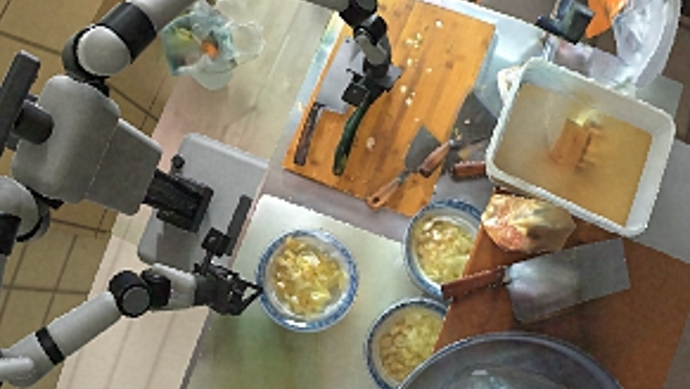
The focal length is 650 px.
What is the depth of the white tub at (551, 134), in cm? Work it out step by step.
Real size ≈ 29.8 cm
Edge pixels: (500, 113), (661, 180)
Apparent size = √((661 − 500)² + (180 − 113)²) = 174 px
Distance = focal length × real size ÷ apparent size = 650 × 29.8 ÷ 174 = 111.3 cm
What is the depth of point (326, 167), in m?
1.444
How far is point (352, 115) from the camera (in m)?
1.427
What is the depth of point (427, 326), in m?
1.337
